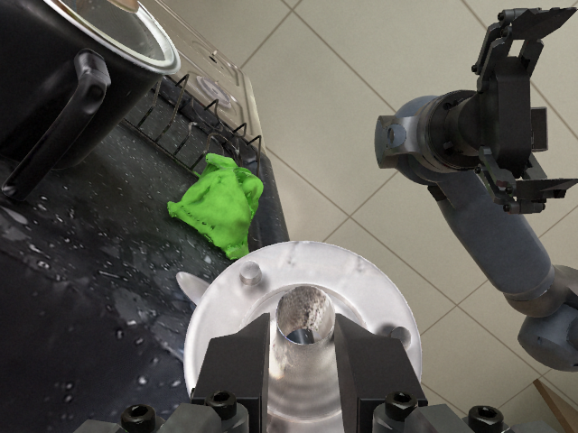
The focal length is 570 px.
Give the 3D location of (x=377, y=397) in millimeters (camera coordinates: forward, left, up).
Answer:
(102, -16, -32)

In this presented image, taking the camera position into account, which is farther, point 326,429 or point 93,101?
point 93,101

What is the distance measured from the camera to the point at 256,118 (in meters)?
1.099

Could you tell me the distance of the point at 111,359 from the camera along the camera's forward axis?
0.402m

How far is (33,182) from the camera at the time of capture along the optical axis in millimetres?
391

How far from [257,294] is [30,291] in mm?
252

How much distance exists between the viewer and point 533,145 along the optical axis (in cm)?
54.5

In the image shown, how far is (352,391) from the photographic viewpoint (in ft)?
0.360

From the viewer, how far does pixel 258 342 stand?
12.5 cm

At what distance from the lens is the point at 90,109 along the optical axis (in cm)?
37.2

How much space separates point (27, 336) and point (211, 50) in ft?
3.408

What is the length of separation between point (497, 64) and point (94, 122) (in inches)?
12.12

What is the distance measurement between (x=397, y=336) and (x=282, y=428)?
43 mm

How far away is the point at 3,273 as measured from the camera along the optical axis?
1.205 feet

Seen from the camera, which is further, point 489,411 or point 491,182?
point 491,182

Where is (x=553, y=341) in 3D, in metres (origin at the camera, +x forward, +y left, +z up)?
(0.736, -0.340, -0.161)

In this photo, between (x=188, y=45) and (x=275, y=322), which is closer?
(x=275, y=322)
